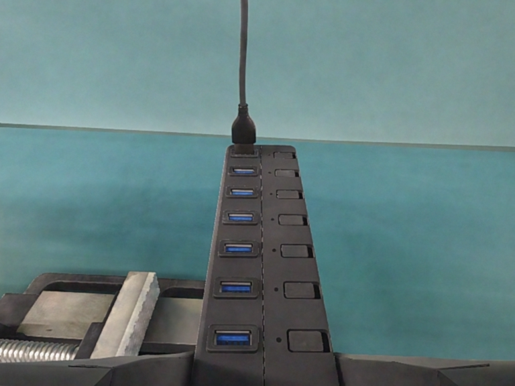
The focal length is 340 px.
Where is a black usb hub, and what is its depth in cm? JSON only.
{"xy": [276, 277], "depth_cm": 13.8}
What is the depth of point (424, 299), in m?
0.277
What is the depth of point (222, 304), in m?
0.127
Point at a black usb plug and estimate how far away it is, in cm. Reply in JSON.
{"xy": [247, 129], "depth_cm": 20.1}
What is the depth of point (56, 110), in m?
0.500
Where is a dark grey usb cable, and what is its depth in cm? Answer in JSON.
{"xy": [243, 29], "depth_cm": 16.6}
